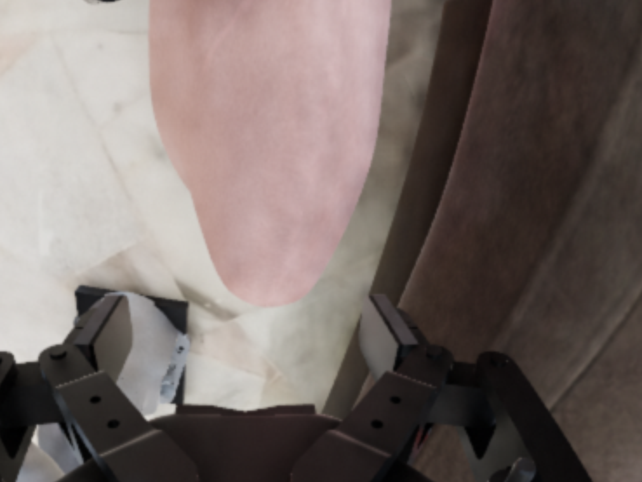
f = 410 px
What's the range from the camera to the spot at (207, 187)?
189 millimetres.

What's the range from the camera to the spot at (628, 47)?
102 millimetres.

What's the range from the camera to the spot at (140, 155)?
461 millimetres.

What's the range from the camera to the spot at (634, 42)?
100 millimetres.

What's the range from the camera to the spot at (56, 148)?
439 millimetres.

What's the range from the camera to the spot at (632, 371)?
112 millimetres.

